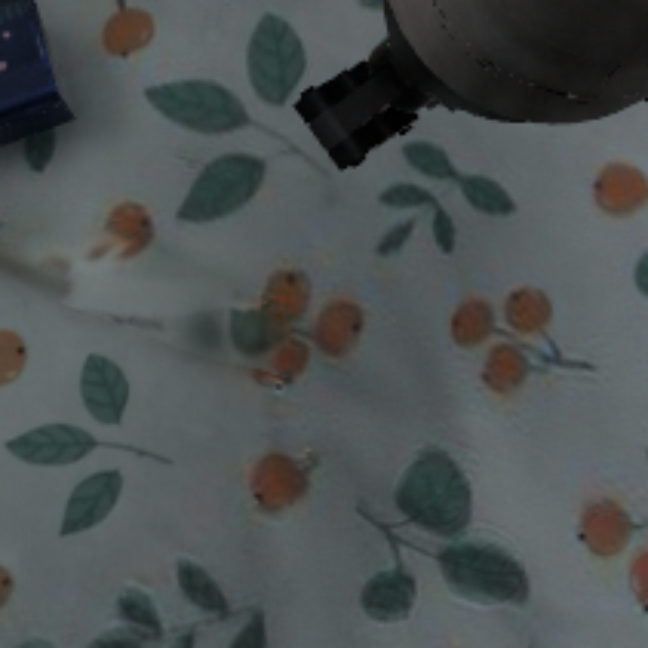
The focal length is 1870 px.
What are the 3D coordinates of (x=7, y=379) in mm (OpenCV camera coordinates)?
(-135, 23, 816)

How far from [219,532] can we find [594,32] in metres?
0.456

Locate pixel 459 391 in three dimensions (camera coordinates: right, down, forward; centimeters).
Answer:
(5.7, 2.8, 78.9)

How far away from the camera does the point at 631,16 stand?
1.128ft

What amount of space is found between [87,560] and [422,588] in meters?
0.138

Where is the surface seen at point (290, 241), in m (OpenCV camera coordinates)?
(-0.015, -0.036, 0.820)

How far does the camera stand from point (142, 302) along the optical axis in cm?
82.0

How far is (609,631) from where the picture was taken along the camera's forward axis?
0.749m

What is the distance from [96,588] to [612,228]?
26.3cm

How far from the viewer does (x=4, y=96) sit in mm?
821

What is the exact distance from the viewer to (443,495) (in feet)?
2.543

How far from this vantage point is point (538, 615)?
2.475 ft

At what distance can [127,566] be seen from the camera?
2.568 ft

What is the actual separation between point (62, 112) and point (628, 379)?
0.277m

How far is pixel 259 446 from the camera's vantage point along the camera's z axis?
2.598 feet

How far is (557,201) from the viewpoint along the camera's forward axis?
0.811m
